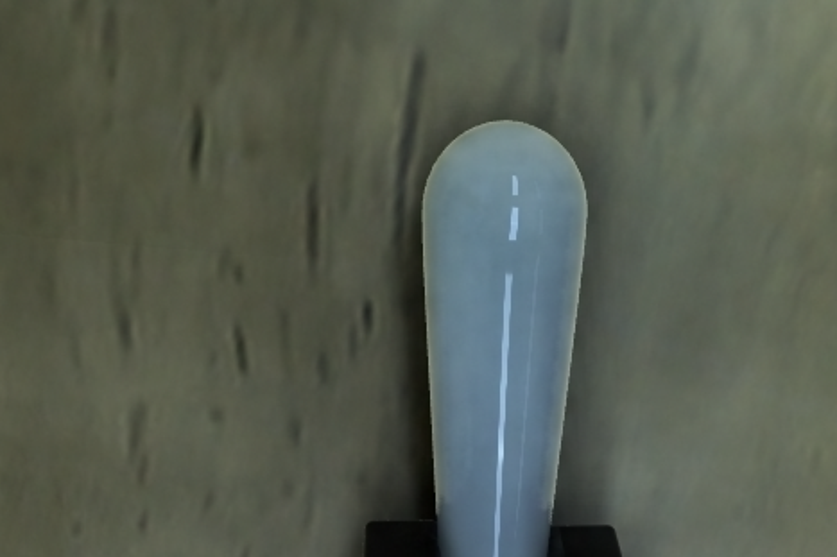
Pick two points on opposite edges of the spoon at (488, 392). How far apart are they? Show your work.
Physical size ≈ 1.2 cm
Edge pixels: (430, 392), (565, 392)
Size in pixels = 565 − 430 = 135 px
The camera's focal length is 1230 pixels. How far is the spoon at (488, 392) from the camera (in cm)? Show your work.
Distance = focal length × physical size ÷ size in pixels = 1230 × 1.2 ÷ 135 = 10.9 cm
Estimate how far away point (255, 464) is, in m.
0.121
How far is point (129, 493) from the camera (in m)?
0.122
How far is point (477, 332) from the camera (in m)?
0.099
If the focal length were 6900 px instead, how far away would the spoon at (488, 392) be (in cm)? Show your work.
Distance = focal length × physical size ÷ size in pixels = 6900 × 1.2 ÷ 135 = 61.3 cm
